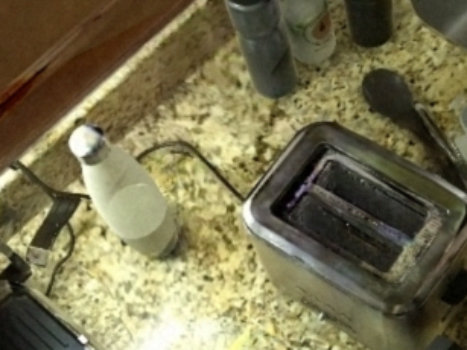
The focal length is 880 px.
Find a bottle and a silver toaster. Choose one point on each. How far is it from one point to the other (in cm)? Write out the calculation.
Bottle: at (116, 198), depth ≈ 111.7 cm
Silver toaster: at (347, 264), depth ≈ 103.2 cm
Offset in the image plane ≈ 30.1 cm
Depth offset = 111.7 − 103.2 = 8.5 cm
Distance = √(offset in the image plane² + depth offset²) = √(30.1² + 8.5²) = 31.3 cm
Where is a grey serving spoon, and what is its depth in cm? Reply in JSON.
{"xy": [387, 98], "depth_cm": 134.7}
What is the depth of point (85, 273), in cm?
129.3
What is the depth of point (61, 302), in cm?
127.8
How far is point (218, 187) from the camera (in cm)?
132.5
